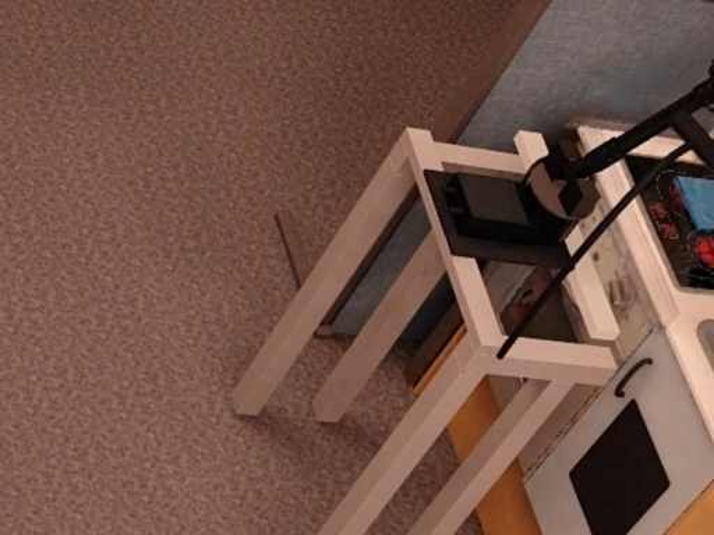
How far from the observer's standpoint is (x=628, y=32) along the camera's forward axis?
371.8cm

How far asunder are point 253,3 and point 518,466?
120.3 centimetres

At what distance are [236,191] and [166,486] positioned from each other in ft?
2.346

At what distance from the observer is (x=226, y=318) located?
404.5cm

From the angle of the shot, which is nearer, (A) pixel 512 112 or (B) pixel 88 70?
(A) pixel 512 112

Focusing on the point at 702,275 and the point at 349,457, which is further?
the point at 349,457

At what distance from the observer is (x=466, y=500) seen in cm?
356.9

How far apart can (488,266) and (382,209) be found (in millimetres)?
411

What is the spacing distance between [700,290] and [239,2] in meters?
1.389

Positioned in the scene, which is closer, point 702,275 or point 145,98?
point 702,275

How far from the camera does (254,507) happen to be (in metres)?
3.795

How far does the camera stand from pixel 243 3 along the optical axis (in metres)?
4.630

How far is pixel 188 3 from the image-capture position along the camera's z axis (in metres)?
4.555

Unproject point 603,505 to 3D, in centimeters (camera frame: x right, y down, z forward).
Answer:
(37.2, 36.0, 361.9)

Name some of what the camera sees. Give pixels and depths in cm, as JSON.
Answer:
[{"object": "white door", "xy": [608, 488], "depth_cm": 361.0}]

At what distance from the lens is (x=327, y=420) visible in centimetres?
397.8

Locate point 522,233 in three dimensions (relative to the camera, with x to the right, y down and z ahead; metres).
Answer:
(0.236, -0.049, 3.421)

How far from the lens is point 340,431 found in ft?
13.098
